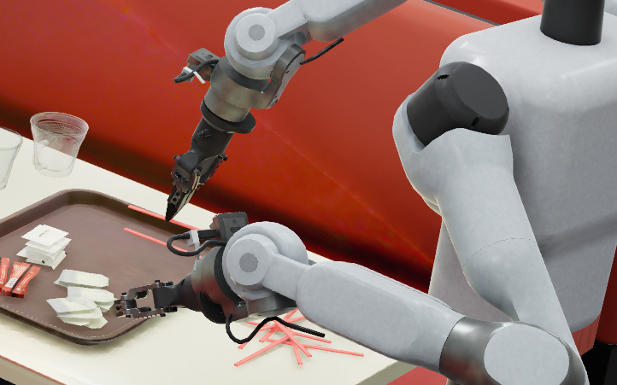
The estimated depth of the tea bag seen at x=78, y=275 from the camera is 3.7 m.
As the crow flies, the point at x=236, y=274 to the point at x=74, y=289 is 0.6 m.
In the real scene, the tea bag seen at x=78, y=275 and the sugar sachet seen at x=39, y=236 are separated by 0.1 m, point to point.
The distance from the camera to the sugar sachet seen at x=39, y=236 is 3.8 m.
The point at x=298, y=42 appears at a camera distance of 3.7 m.
